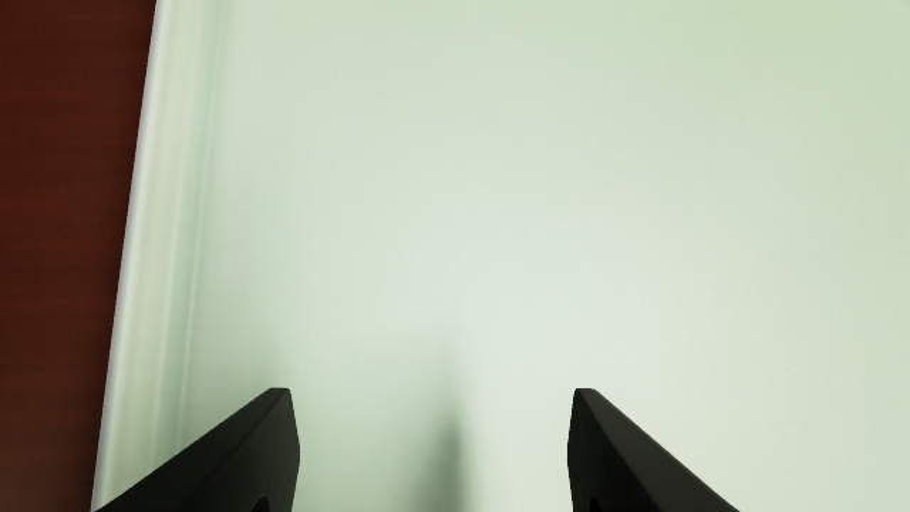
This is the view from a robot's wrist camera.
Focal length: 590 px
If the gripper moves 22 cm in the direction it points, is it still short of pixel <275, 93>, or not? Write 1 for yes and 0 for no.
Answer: 0
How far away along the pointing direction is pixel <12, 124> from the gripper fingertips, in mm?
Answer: 98 mm
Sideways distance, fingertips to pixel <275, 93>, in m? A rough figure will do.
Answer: left by 0.05 m
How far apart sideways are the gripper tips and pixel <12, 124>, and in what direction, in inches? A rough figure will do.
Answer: left by 5 in
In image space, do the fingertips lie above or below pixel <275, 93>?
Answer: below
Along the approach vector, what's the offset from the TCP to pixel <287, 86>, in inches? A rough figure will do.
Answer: 4 in
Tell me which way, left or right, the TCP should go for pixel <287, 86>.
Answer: left
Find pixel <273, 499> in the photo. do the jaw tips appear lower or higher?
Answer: higher
